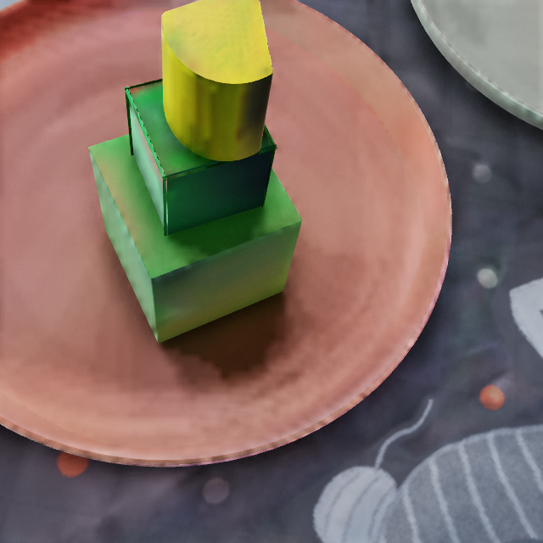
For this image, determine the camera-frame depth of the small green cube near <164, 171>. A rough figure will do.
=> 0.18 m.
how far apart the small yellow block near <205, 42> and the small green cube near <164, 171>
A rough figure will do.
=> 0.04 m.
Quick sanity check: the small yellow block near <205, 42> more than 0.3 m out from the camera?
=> No.
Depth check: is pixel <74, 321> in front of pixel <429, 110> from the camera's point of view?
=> Yes.
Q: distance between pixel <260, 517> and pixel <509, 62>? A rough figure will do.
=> 0.23 m.
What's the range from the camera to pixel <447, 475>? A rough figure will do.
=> 0.24 m.
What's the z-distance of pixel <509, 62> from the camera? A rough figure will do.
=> 0.33 m.
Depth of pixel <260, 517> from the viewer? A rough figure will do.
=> 0.23 m.
